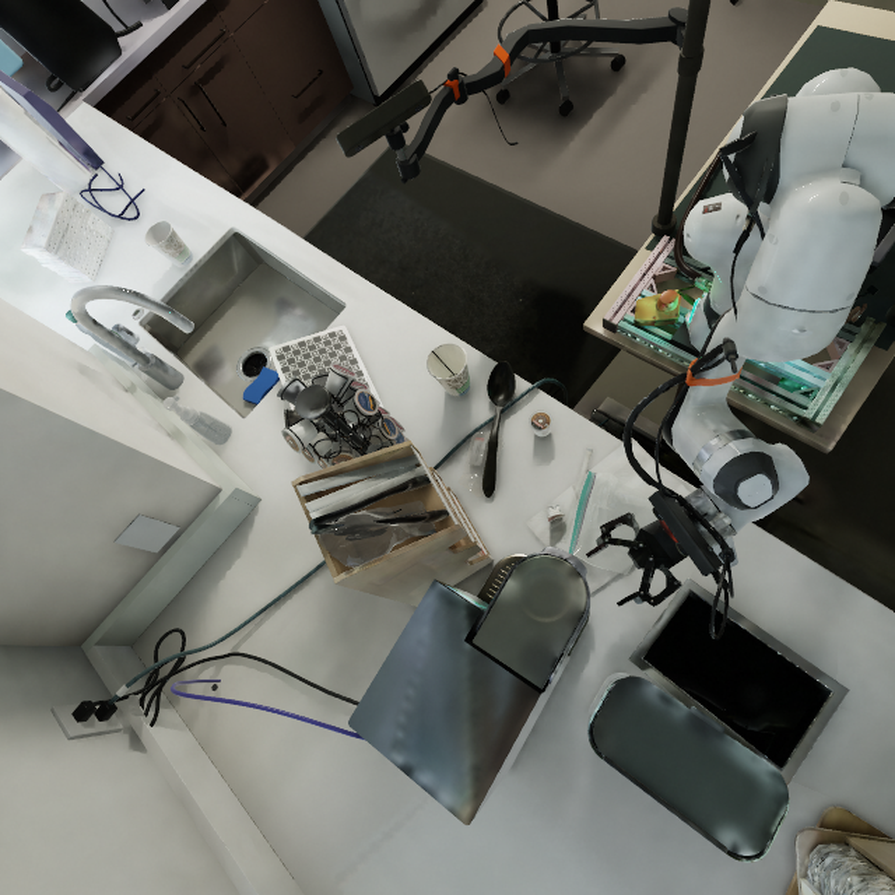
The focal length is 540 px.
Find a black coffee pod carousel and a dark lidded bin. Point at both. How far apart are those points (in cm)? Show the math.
Black coffee pod carousel: at (309, 406), depth ≈ 91.0 cm
Dark lidded bin: at (704, 790), depth ≈ 69.4 cm
Gap across the image ≈ 76.4 cm
Depth gap = 91.0 - 69.4 = 21.6 cm
Total distance = sqrt(gap across the image^2 + depth gap^2) = sqrt(76.4^2 + 21.6^2) = 79.4 cm
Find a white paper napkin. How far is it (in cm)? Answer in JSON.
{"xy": [537, 523], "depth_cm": 108.7}
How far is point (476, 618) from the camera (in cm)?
73.5
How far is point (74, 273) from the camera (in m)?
1.652
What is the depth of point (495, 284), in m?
2.361
